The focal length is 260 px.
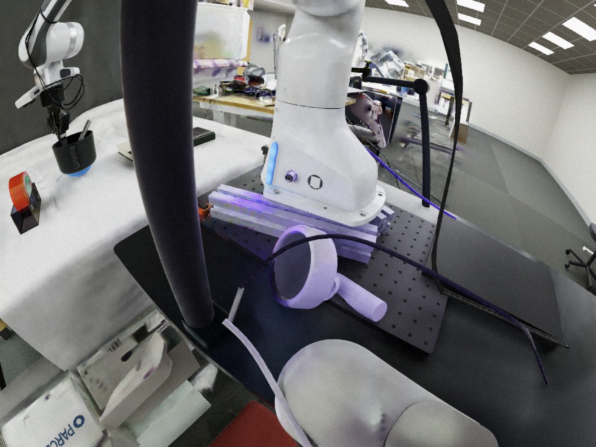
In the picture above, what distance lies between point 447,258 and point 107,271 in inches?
26.05

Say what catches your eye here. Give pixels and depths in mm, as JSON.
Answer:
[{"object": "black cup", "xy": [85, 156], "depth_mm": 484}, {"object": "translucent open box", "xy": [22, 222], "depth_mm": 358}]

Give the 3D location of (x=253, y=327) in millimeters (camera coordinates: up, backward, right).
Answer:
(-129, -300, -55)

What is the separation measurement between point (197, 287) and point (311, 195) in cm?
22.8

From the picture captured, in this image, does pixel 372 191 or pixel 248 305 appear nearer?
pixel 248 305

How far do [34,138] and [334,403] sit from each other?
54.69 inches

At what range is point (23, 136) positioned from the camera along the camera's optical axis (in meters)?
0.612

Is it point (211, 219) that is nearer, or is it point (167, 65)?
point (167, 65)

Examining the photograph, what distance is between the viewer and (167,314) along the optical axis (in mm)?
294

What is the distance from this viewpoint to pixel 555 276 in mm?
408

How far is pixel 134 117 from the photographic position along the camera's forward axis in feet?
0.330

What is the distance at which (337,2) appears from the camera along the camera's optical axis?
0.746 feet

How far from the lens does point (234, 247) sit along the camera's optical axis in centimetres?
40.8

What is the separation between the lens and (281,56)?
310 millimetres

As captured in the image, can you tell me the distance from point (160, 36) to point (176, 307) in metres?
0.314

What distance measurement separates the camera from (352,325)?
1.035 ft

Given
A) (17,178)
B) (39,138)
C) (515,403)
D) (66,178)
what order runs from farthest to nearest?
(39,138) → (66,178) → (17,178) → (515,403)

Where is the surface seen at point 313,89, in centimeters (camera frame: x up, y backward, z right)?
(17.9, -31.5, 2.1)
